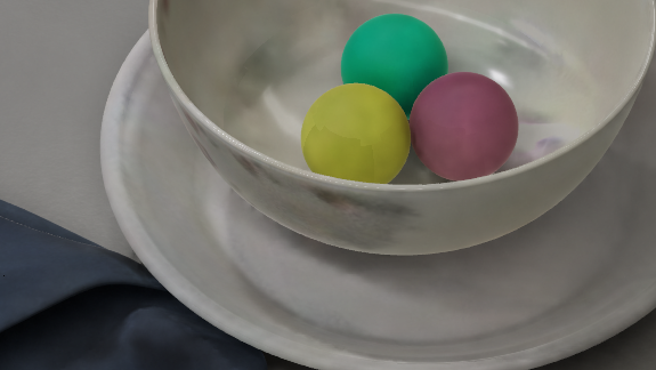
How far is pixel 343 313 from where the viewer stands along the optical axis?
111.3cm

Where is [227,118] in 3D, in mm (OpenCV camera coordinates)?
(-36, -24, 1149)

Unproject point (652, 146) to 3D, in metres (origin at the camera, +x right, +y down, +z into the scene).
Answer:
(0.119, -0.014, 1.158)

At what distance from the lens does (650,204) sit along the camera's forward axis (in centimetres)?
113.9

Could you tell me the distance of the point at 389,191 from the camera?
3.435ft

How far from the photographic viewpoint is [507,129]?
1122 millimetres

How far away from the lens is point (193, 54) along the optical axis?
45.03 inches

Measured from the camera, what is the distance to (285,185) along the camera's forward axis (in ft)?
3.483

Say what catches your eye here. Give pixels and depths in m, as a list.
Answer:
- pink ball [458,118]: 1.116 m
- yellow ball [371,145]: 1.112 m

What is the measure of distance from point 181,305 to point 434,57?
0.131 m

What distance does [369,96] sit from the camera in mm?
1118

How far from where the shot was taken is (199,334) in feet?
3.570

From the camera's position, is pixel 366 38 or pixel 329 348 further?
pixel 366 38

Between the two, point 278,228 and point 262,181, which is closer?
point 262,181

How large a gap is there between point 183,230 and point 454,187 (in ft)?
0.403

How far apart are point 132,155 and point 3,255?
0.210 feet
